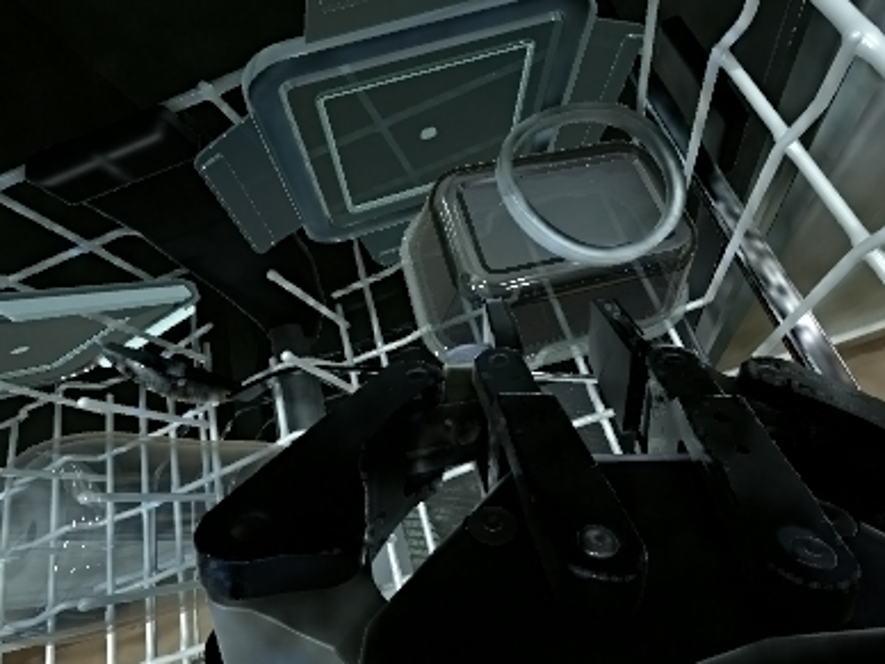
Along its own axes, the gripper should go toward the plastic snap lid at <384, 138> by two inches left and two inches up.
Along its own axes, the gripper should go toward the surface at <573, 49> by one inch right and three inches up.
Along its own axes, the gripper should go toward the ring at <646, 138> by three inches right and two inches up.
Right now, the surface at <215, 265> is ten inches from the gripper tips.
In camera coordinates, the plastic snap lid at <384, 138> has a depth of eleven inches.
The ring at <646, 138> lies ahead of the gripper tips, along the gripper axis, by five inches.
